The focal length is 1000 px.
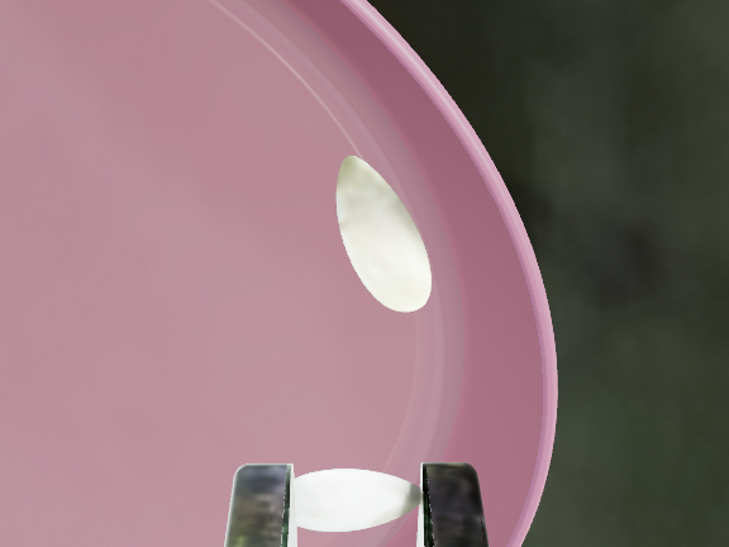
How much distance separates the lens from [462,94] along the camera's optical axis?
0.14 meters

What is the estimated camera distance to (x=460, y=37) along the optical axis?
0.13 m

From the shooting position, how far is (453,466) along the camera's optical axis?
0.12m

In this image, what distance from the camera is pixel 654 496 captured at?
182 mm

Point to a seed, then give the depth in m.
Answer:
[329, 494], 0.124 m

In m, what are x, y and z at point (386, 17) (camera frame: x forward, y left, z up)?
(0.129, -0.003, 0.033)

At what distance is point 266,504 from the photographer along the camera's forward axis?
0.12 meters

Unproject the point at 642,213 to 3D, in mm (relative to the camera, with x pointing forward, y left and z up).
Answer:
(147, -41, 9)

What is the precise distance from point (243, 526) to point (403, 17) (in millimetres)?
67

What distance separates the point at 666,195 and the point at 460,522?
60 mm

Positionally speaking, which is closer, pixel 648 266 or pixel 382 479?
pixel 382 479

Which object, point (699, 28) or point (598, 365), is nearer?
point (699, 28)

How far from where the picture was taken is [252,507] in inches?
4.53

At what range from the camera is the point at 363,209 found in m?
0.14

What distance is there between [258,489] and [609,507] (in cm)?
8.9

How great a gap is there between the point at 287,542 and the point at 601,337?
7.1 cm

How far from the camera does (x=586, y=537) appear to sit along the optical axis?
0.617 feet

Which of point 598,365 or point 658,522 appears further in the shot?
point 658,522
